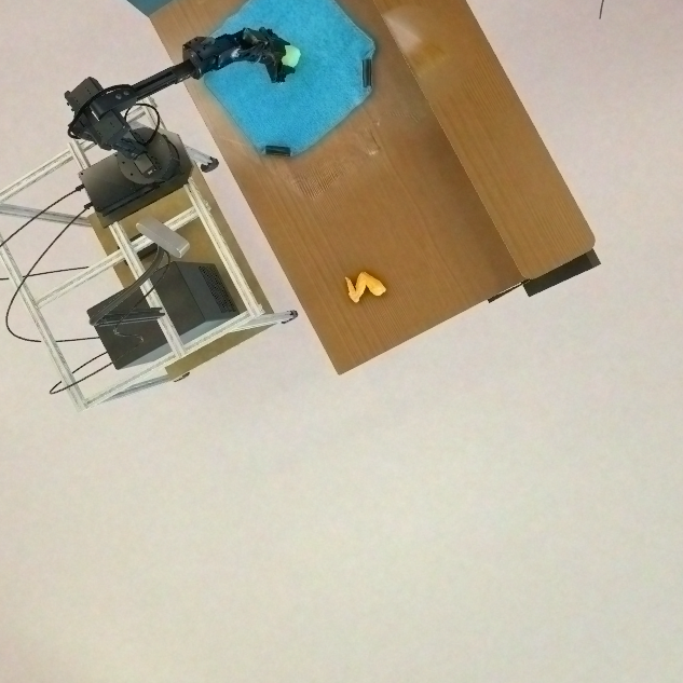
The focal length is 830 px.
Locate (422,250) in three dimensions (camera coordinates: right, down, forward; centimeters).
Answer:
(15.0, -16.8, 153.9)

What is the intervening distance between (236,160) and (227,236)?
590mm

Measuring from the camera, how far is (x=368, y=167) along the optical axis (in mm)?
1544

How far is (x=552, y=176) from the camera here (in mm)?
1373

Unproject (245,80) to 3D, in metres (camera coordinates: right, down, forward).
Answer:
(-0.183, -0.498, 1.566)

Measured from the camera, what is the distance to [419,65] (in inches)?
54.87

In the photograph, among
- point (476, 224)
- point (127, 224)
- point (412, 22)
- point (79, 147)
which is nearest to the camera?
point (412, 22)

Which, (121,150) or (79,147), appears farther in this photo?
(79,147)

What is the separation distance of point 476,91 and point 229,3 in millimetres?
525

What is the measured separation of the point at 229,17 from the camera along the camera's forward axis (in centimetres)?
156.1

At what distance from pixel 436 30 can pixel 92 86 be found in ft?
1.875

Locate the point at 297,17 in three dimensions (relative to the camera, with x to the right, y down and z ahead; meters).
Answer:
(-0.083, -0.607, 1.543)

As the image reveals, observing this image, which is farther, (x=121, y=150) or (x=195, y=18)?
(x=195, y=18)

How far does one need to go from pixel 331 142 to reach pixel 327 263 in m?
0.226

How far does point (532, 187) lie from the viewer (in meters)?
1.379

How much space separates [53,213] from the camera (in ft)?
6.685

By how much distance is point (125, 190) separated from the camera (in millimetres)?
1611

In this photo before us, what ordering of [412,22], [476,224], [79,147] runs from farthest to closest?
[79,147] > [476,224] > [412,22]

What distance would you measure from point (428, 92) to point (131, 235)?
42.66 inches

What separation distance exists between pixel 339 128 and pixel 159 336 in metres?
0.663

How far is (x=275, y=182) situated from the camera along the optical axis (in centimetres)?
157.3

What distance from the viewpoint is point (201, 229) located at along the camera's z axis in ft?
7.116

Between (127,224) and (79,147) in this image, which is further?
(127,224)
